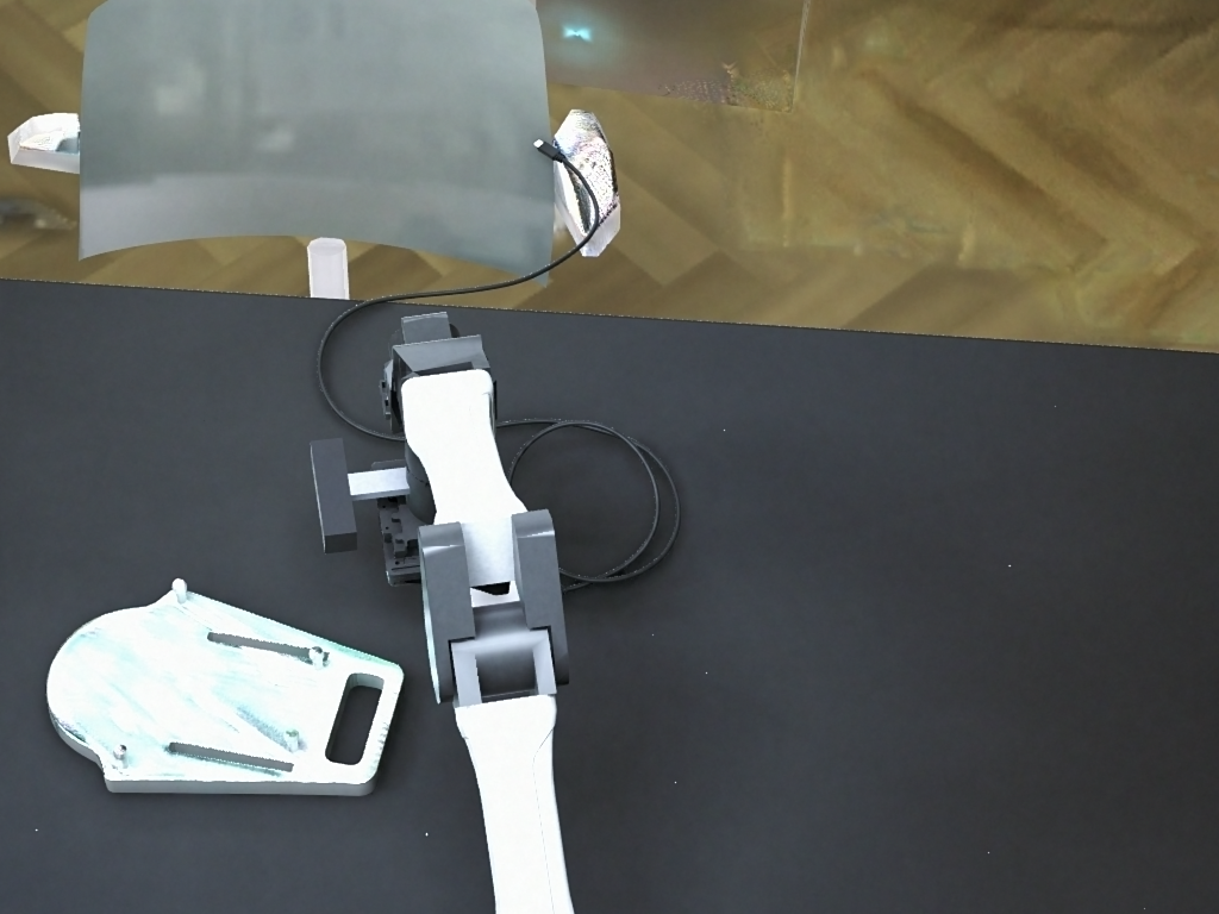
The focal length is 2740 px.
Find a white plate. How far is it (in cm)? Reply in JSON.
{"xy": [204, 676], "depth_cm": 220.2}
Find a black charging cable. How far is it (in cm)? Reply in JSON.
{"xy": [606, 576], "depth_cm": 228.8}
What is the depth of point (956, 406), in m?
2.426
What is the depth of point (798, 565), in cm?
231.2
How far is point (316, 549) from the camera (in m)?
2.311
